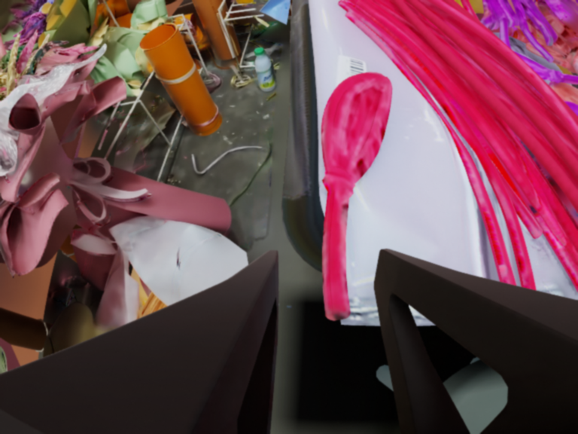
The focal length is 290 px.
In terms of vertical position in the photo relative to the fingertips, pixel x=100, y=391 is further down.
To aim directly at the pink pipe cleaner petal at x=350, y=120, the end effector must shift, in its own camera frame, up.
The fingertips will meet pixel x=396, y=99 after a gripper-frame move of 5.3 centimetres to the right, 4.9 centimetres up and 10.3 centimetres forward.
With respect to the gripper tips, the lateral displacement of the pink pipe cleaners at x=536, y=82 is 13.7 centimetres to the right.
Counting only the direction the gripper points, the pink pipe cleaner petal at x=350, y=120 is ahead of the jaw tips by 6.8 centimetres.
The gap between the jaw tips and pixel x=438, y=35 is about 18.8 centimetres.
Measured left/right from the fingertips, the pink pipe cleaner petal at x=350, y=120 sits 1.7 centimetres to the right.
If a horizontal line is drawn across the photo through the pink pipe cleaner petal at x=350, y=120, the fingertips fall below it.
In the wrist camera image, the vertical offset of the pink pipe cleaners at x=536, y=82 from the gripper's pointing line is 7.4 centimetres up.
